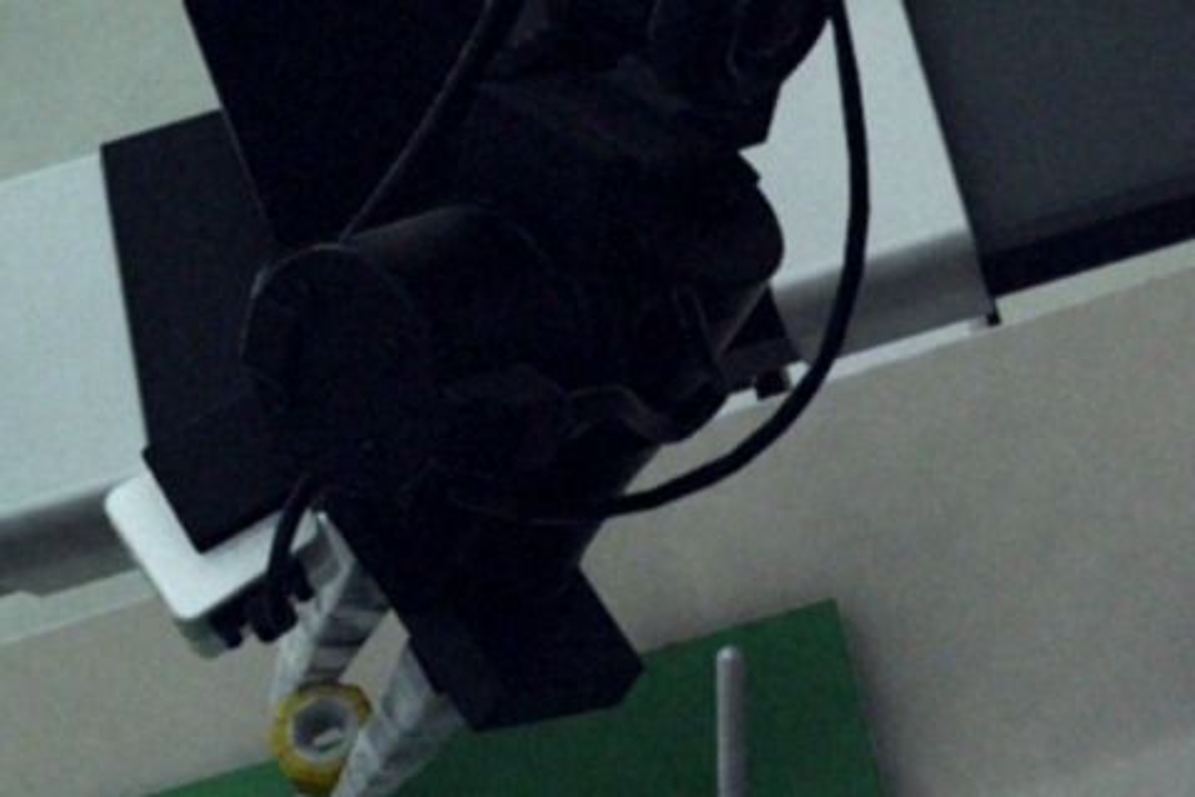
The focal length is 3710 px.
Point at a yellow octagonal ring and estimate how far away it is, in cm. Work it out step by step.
Pixel: (309, 721)
Edges: (291, 779), (337, 682)
Apparent size = √((337 - 291)² + (779 - 682)²) = 107 px
True size ≈ 2.8 cm
Depth = focal length · true size / apparent size = 3710 · 2.8 / 107 = 97.1 cm
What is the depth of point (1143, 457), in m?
1.046
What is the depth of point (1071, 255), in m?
1.184
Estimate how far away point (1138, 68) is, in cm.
120.2
